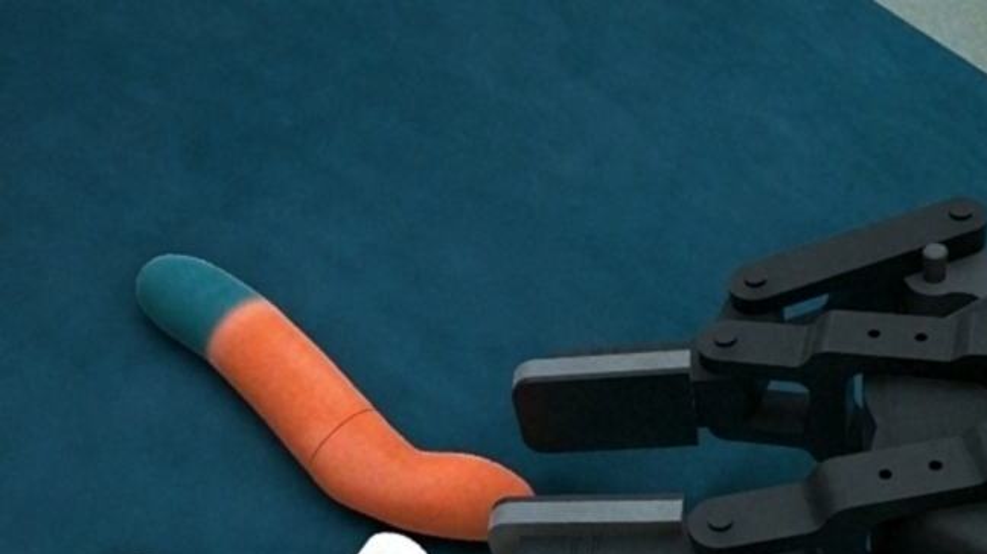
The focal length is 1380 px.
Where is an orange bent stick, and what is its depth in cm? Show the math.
Position in the image: (249, 334)
Edge pixels: (223, 375), (283, 314)
Size in pixels = sqrt((283 - 223)^2 + (375 - 314)^2) = 86 px
True size: about 1.8 cm
Distance from the camera = focal length * true size / size in pixels = 1380 * 1.8 / 86 = 28.9 cm
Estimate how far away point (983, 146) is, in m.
0.489
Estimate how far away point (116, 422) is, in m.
0.283
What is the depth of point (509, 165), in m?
0.385
